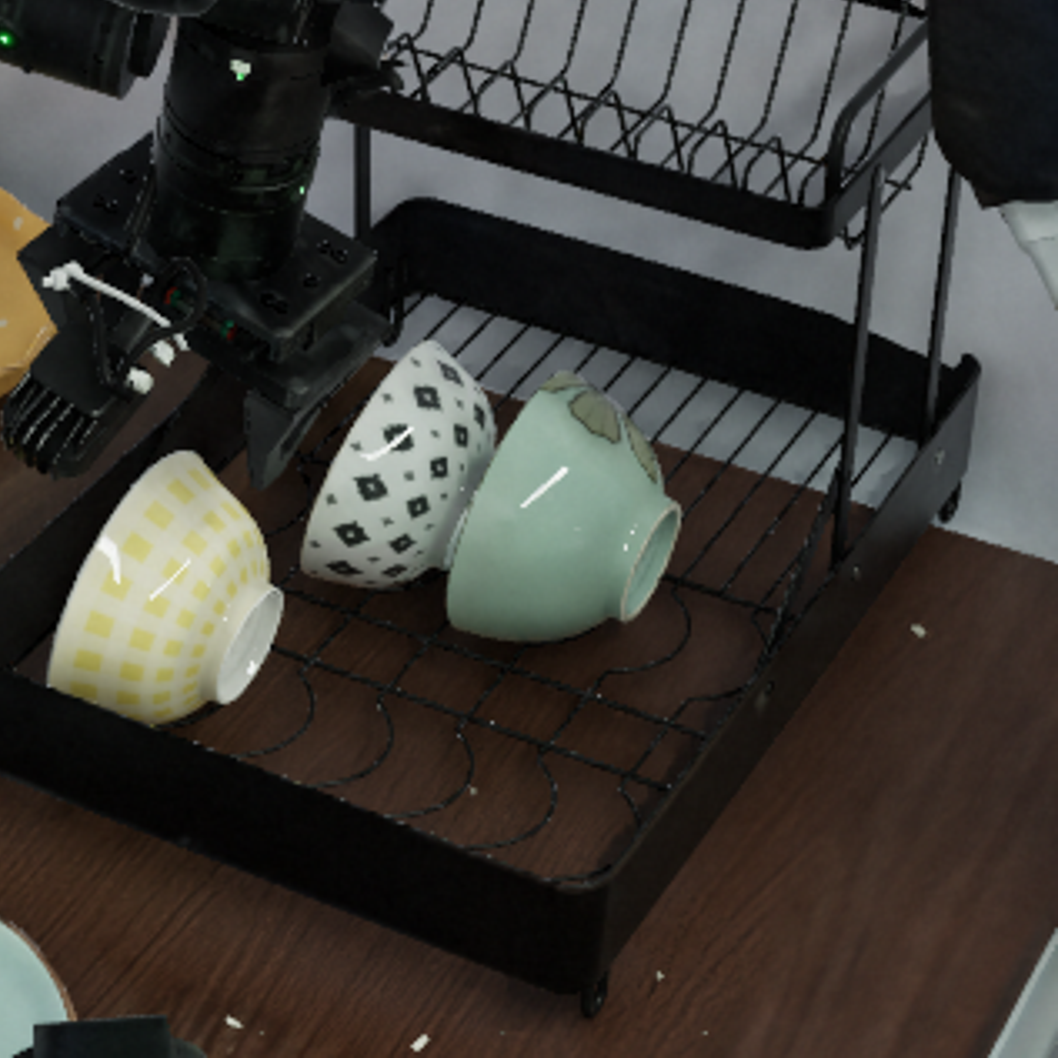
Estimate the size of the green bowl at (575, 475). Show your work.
Physical span ≈ 10.0 cm
Edges: (515, 640), (627, 415)
Span in pixels = √((627 − 515)² + (640 − 415)²) = 251 px
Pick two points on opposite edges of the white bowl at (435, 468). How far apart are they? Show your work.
Physical span ≈ 10.1 cm
Edges: (362, 587), (450, 357)
Span in pixels = √((450 − 362)² + (587 − 357)²) = 246 px
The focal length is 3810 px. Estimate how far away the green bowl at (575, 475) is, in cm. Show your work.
Depth = focal length × physical span ÷ span in pixels = 3810 × 10.0 ÷ 251 = 151.8 cm
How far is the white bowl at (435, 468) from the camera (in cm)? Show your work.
Depth = focal length × physical span ÷ span in pixels = 3810 × 10.1 ÷ 246 = 156.4 cm
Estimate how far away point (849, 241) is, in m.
1.467
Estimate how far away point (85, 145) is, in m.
1.846
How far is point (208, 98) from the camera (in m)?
1.307
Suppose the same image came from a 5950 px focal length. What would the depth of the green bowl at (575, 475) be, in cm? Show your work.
Depth = focal length × physical span ÷ span in pixels = 5950 × 10.0 ÷ 251 = 237.1 cm
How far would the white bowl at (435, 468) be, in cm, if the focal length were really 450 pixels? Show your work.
Depth = focal length × physical span ÷ span in pixels = 450 × 10.1 ÷ 246 = 18.5 cm
